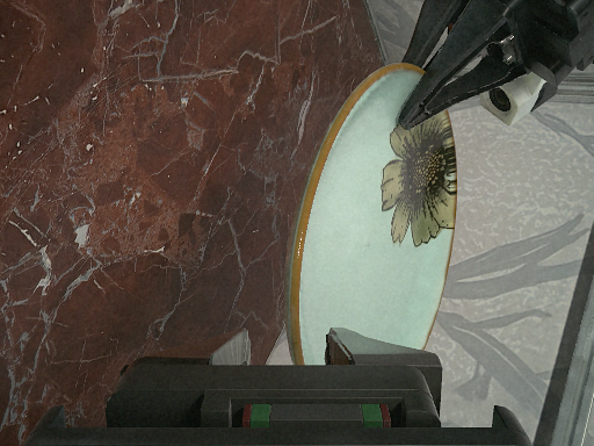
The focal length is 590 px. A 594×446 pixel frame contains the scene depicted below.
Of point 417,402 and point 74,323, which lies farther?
point 74,323

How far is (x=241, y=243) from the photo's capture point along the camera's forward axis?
2.355ft

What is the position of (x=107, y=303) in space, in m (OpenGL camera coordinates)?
(-0.180, -0.076, -0.557)

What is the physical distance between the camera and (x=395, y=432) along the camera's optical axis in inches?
4.53

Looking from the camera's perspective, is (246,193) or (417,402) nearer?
(417,402)

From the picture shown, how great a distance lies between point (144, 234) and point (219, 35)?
226mm

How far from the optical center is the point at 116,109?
0.53m

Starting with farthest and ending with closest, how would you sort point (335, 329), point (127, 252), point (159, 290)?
point (159, 290), point (127, 252), point (335, 329)

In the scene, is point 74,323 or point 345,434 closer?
point 345,434

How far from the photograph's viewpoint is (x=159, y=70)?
565 millimetres

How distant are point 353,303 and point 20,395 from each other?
1.067ft

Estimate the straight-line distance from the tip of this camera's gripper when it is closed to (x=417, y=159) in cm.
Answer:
19.6

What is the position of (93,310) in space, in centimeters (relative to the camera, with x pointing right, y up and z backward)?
(-18.9, -8.1, -54.4)

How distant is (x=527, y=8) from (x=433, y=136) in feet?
0.32

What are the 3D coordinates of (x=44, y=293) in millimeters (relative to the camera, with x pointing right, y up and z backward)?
(-214, -59, -498)

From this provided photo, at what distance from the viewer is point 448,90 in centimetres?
34.1

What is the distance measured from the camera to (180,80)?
1.935ft

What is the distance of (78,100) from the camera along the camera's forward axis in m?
0.50

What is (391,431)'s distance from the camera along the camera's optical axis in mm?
115

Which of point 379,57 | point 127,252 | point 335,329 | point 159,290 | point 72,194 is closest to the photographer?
point 335,329

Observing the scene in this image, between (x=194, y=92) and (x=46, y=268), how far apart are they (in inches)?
9.13

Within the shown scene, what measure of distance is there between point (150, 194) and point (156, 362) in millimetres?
458

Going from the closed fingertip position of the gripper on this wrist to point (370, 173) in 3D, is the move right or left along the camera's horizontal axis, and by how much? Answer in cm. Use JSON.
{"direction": "right", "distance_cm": 4.5}

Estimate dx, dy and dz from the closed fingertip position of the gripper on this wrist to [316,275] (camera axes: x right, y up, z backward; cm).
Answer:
(1.3, 2.0, -7.6)

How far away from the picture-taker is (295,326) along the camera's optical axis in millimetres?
250

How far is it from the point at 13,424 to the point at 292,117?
47.2 centimetres

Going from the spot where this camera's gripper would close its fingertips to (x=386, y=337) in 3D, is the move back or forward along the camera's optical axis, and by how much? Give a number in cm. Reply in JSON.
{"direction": "forward", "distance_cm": 15.8}
